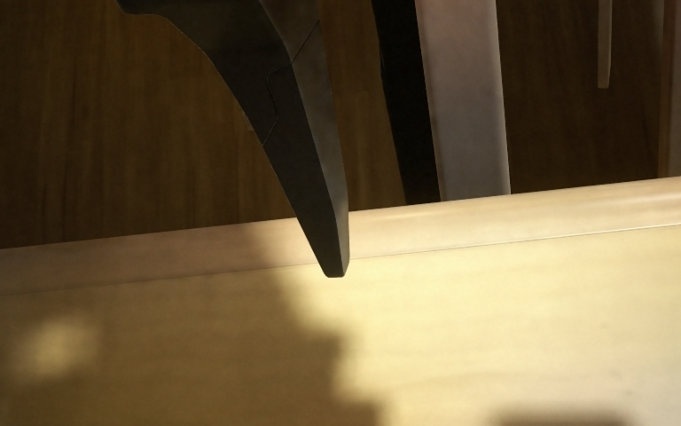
When the point at (160, 59) and the point at (299, 322) are compared by distance to the camera, the closer is the point at (299, 322).
Measured from the camera, the point at (395, 170) is 1.48 m away.
The depth of the point at (130, 151) is 1.53 m.
The distance between the lens and the point at (537, 155) is 1.47 m.
